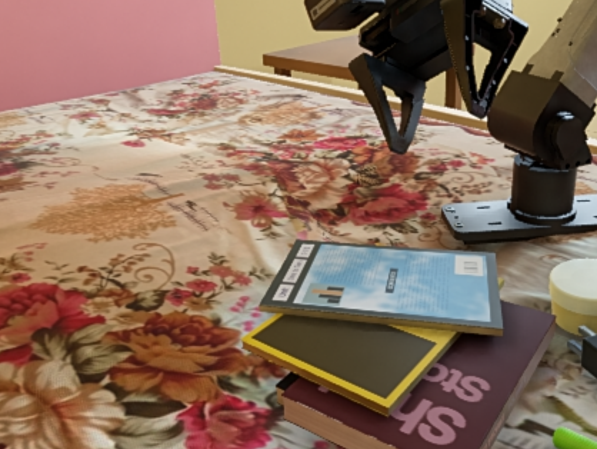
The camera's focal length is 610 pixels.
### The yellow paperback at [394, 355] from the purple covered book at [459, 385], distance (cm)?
4.5

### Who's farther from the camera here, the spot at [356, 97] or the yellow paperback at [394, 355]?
spot at [356, 97]

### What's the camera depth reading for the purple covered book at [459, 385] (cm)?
39.3

